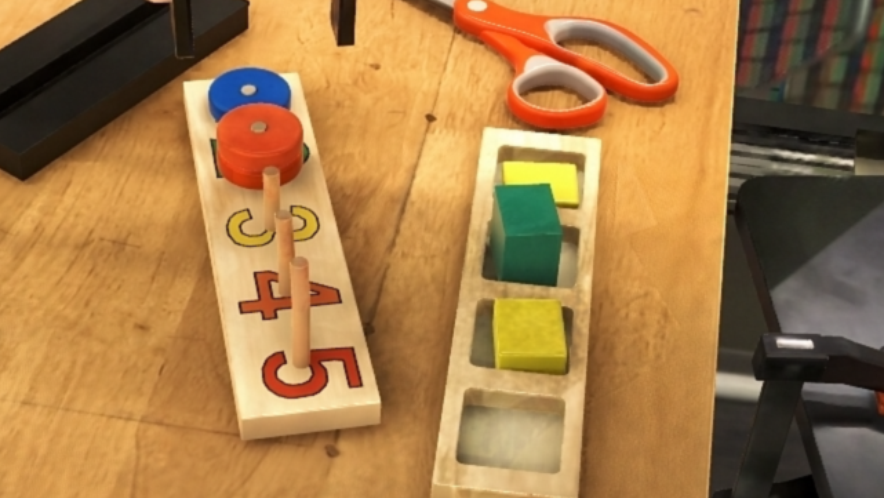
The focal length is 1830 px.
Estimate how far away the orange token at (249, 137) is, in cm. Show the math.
Real span ≈ 3.6 cm
Edge pixels: (216, 137), (303, 137)
Span in pixels = 303 - 216 = 87 px
Distance from the camera = focal length · real span / span in pixels = 1830 · 3.6 / 87 = 75.7 cm
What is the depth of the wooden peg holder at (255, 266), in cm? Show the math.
Real span ≈ 5.4 cm
Edge pixels: (211, 264), (340, 242)
Span in pixels = √((340 - 211)² + (264 - 242)²) = 131 px
Distance from the camera = focal length · real span / span in pixels = 1830 · 5.4 / 131 = 75.4 cm
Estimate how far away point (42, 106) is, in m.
0.813
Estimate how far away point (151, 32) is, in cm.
86.1
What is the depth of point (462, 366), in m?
0.707
